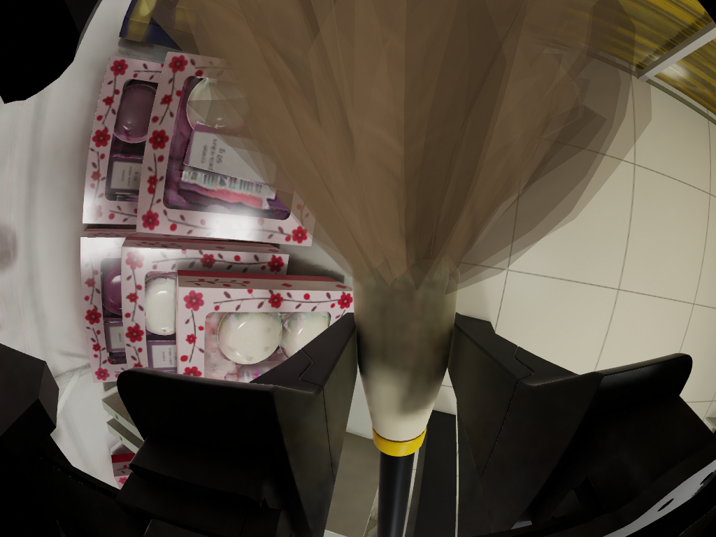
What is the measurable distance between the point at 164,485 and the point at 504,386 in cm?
6.9

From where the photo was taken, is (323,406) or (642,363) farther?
(323,406)

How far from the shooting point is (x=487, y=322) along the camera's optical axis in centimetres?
130.8

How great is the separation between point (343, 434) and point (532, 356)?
5.5 centimetres

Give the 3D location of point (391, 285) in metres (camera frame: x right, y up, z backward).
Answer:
(0.009, -0.004, -0.081)

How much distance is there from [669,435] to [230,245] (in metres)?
0.329

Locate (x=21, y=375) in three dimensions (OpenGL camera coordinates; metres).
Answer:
(-0.055, -0.017, -0.029)

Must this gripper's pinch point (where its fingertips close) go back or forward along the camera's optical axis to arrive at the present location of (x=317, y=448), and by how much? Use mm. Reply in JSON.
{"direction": "back", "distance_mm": 55}

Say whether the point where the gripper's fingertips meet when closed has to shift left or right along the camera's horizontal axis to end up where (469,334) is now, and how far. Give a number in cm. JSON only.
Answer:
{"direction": "right", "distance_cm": 1.8}

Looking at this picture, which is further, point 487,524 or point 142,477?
point 487,524

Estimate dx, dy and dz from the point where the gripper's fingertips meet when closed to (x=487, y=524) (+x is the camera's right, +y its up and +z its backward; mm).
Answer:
(187, -375, -240)

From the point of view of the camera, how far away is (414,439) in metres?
0.100

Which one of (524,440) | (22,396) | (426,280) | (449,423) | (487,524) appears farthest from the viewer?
(449,423)

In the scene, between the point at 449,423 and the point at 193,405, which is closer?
the point at 193,405

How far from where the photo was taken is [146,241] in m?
0.250

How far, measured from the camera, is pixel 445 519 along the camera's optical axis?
31.79 inches

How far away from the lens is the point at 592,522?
23 mm

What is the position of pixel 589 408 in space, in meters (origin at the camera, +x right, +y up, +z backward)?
(0.035, -0.021, -0.036)

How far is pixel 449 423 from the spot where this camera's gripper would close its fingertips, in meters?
1.508

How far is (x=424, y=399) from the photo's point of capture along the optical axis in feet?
0.301

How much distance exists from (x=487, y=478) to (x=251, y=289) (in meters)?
0.221

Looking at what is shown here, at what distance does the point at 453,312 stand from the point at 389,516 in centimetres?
10.4

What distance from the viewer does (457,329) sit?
3.57 inches

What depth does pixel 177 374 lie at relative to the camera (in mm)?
38

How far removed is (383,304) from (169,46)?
358 mm

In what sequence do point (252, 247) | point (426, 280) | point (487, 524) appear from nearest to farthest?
point (426, 280) → point (252, 247) → point (487, 524)

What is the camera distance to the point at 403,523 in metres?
0.118
